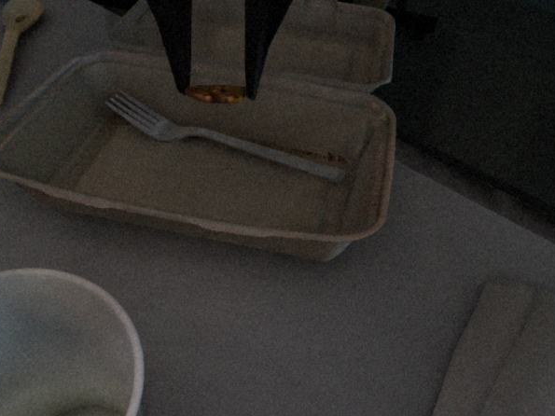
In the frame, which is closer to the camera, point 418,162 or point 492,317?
point 492,317

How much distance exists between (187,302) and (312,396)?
9.2 cm

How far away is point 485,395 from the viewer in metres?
0.276

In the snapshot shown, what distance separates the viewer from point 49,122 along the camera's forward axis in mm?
357

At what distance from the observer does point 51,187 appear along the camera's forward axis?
28.4 cm

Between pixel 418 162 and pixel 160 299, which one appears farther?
pixel 418 162

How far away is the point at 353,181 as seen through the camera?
0.370 meters

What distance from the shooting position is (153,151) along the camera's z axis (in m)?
0.379

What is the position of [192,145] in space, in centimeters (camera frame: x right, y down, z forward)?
(-6.2, -4.6, 38.8)

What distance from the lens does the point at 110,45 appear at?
18.74 inches

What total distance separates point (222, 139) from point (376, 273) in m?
0.146

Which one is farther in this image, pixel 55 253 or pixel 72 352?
pixel 55 253

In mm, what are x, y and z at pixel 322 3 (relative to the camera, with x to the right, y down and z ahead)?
(43, -194, 501)

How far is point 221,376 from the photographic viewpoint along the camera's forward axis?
0.949 feet

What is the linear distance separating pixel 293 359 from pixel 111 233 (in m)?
0.145

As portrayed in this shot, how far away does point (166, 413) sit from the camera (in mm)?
276

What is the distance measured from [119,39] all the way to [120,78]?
0.159ft
